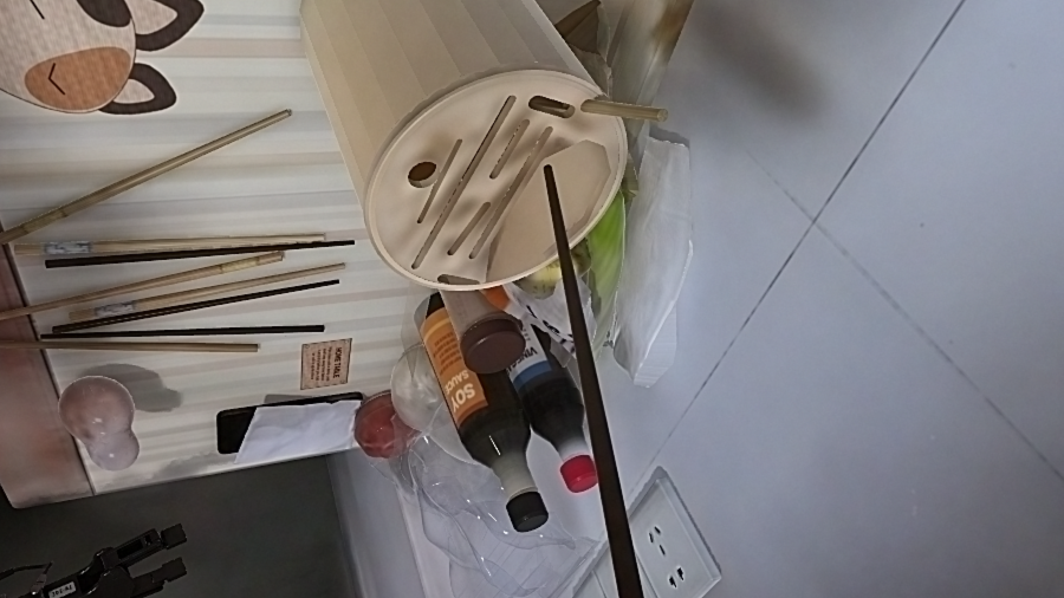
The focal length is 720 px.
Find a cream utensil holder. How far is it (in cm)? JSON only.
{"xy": [448, 89], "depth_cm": 34.1}
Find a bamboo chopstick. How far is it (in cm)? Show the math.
Pixel: (181, 294)
Endpoints: (68, 317), (345, 265)
Size in pixels = √((345 − 68)² + (317 − 265)²) = 282 px
Real size ≈ 23.9 cm
Depth = focal length × real size ÷ size in pixels = 720 × 23.9 ÷ 282 = 61.0 cm
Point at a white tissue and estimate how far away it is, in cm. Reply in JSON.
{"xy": [328, 426], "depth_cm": 84.1}
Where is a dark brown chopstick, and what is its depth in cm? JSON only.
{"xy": [622, 546], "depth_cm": 20.0}
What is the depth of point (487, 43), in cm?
35.8
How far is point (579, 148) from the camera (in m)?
0.450
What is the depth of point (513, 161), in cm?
38.2
